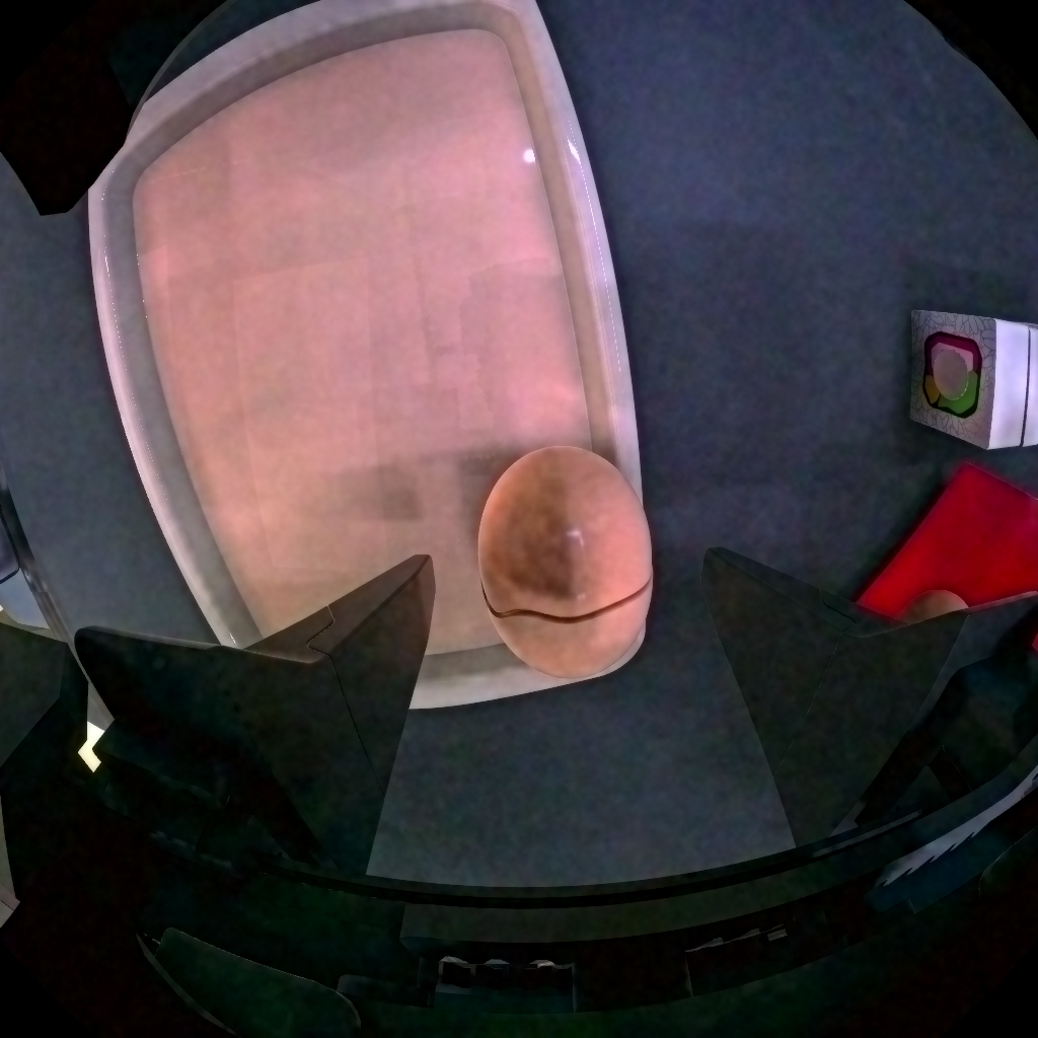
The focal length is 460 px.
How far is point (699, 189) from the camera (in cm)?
9.4
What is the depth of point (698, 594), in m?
0.143
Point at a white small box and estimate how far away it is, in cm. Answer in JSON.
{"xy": [970, 394], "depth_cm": 8.4}
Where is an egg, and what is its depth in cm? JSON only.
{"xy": [541, 531], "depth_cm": 8.9}
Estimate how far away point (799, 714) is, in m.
0.067
